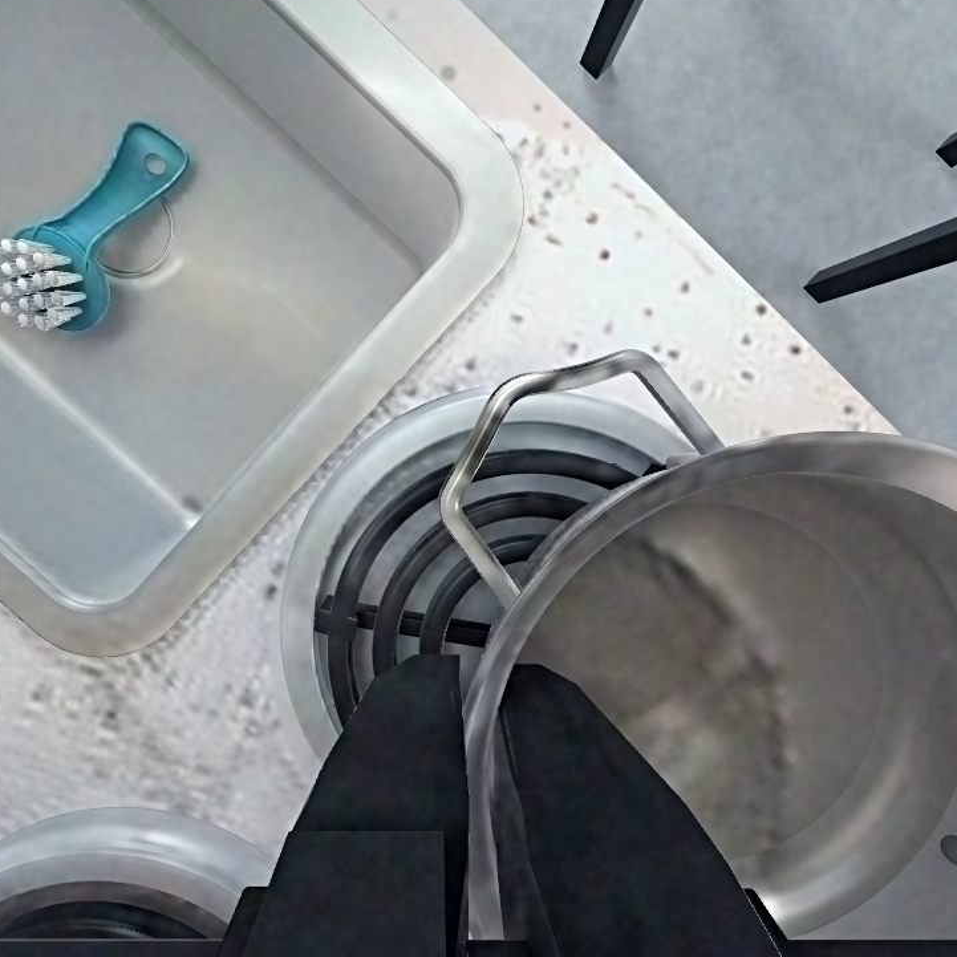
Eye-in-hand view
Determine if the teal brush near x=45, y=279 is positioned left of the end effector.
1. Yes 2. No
1
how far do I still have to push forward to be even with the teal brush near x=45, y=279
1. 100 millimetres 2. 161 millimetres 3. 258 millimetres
1
